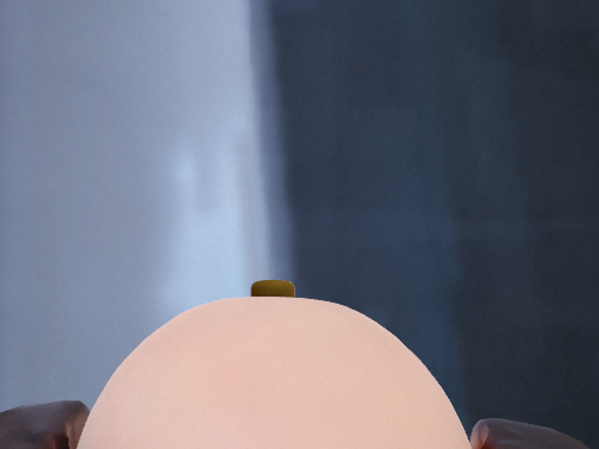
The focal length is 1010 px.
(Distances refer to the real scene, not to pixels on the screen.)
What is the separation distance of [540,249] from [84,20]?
0.538 feet

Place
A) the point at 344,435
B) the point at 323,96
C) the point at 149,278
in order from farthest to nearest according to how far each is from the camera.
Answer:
the point at 323,96 > the point at 149,278 > the point at 344,435

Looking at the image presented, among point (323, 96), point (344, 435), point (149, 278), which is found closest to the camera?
point (344, 435)

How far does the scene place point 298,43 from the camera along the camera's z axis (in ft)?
1.09

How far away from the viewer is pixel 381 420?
11.5 centimetres

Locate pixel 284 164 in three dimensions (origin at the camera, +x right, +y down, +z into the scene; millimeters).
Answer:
(-5, -19, 319)

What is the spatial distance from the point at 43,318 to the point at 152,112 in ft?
0.24

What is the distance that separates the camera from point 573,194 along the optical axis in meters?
0.32

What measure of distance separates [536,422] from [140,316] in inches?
4.79

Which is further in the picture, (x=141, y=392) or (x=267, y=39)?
(x=267, y=39)

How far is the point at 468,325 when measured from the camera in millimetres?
308

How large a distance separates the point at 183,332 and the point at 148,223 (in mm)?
188

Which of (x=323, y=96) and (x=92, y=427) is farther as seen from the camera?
(x=323, y=96)

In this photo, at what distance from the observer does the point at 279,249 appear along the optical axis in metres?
0.31

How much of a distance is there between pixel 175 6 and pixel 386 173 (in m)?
0.09

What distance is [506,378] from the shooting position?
0.30 m

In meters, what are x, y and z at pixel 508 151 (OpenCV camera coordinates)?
(0.068, -0.024, 0.326)

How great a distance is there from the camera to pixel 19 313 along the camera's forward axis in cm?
29.9

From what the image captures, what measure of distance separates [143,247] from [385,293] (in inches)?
2.95

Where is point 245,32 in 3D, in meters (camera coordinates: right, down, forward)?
(-0.018, -0.063, 0.332)

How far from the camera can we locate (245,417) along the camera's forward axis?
0.366ft

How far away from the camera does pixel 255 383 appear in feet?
0.38

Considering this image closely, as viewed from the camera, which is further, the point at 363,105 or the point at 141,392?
the point at 363,105
